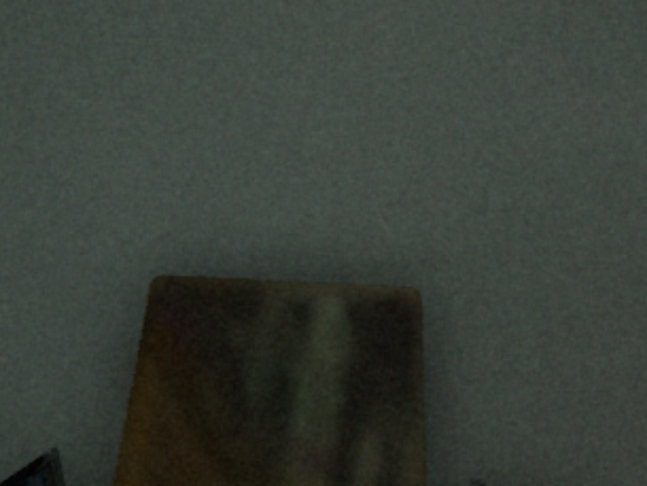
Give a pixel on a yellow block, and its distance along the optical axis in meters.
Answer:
[272,410], 0.090 meters

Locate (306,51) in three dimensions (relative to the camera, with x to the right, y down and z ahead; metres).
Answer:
(-0.006, -0.056, 0.142)

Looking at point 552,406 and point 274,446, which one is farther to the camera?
point 552,406

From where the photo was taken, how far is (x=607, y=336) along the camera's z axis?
128mm

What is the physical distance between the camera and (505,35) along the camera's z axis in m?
0.15

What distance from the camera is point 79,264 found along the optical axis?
12.4 centimetres

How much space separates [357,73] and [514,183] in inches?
2.20

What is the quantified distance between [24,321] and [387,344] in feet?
0.32

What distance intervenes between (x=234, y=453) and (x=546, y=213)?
0.11 meters

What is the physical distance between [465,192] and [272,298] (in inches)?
2.64

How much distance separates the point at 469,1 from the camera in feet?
0.49

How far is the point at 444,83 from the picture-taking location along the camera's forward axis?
0.14 m

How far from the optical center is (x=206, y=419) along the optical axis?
0.09 metres

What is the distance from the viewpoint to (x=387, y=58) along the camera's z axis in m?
0.14

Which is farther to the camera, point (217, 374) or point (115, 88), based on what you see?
point (115, 88)

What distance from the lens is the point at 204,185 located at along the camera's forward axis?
5.16 inches

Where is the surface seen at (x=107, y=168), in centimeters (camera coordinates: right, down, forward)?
(-6.2, -2.1, 13.1)

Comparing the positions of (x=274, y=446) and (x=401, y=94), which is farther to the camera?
(x=401, y=94)
